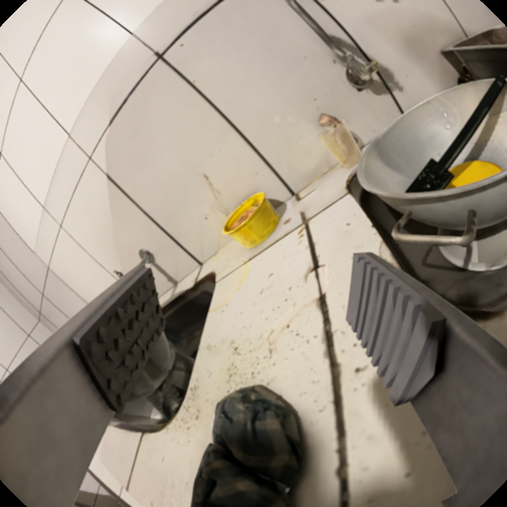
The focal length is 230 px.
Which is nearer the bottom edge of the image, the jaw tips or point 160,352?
point 160,352
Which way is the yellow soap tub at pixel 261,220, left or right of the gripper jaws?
right
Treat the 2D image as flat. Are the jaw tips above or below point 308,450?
above
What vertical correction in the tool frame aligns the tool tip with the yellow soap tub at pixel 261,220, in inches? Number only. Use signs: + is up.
-1.7
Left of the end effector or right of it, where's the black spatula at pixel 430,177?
right
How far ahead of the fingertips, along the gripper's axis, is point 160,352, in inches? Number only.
10.9
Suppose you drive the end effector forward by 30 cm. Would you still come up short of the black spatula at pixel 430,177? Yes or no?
no
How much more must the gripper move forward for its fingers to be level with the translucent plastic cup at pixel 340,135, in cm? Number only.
35.7
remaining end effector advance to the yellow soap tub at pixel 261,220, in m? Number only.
0.375
